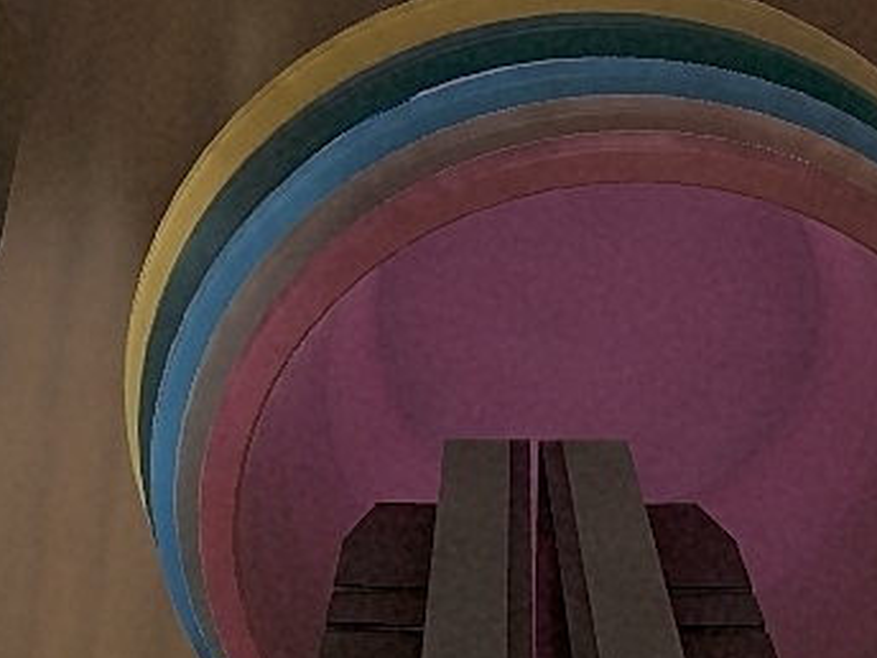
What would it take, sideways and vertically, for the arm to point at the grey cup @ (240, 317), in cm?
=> Just 2.3 centimetres to the left and 1.7 centimetres up.
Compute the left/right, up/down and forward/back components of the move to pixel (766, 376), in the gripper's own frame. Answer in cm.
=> The TCP reaches pixel (766, 376) after a tool-frame translation of 3.0 centimetres to the right, 1.2 centimetres down and 5.8 centimetres forward.
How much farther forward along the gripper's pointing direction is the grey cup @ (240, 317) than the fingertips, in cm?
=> 1.2 centimetres or so.
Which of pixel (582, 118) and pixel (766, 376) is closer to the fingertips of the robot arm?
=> Pixel (582, 118) sits closer.
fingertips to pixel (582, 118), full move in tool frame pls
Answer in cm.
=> The TCP reaches pixel (582, 118) after a tool-frame translation of 0.4 centimetres to the right, 3.4 centimetres up and 1.2 centimetres forward.
